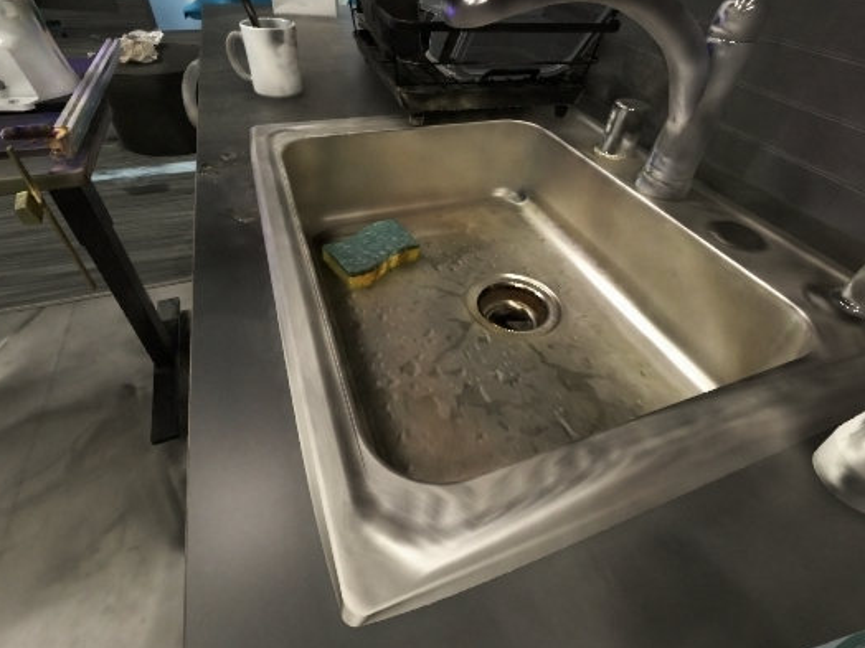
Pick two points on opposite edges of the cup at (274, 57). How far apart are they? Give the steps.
Real size ~ 10.2 cm
Edges: (231, 63), (298, 55)
Size in the image = sqrt((298 - 231)**2 + (63 - 55)**2) = 67 px
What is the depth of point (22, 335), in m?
1.368
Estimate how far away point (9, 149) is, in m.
0.521
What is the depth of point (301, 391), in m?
0.258
